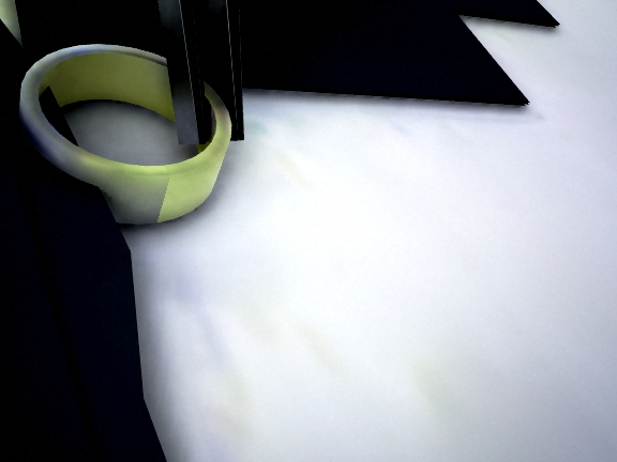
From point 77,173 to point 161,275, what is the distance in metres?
0.058

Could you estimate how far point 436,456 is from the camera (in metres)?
0.301

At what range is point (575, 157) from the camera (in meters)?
0.523

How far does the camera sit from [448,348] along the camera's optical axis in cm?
34.6

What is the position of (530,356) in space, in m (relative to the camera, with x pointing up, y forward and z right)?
(-0.063, 0.363, 0.111)

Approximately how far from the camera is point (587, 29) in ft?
2.340

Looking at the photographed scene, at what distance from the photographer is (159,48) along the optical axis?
16.71 inches

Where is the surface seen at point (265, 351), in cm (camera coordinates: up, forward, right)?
(-5.2, 30.6, -1.9)

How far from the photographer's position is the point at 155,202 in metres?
0.320

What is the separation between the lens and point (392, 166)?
0.436 metres

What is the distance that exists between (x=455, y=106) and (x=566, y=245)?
133 mm

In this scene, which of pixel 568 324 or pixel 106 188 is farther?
pixel 568 324

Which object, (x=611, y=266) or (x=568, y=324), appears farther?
(x=611, y=266)

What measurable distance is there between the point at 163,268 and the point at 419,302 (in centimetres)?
13.1

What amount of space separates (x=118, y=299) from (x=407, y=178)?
0.218 meters

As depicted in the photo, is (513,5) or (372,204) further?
(513,5)

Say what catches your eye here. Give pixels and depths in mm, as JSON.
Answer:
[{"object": "tape roll", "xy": [132, 186], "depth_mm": 308}]

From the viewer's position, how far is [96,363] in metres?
0.248
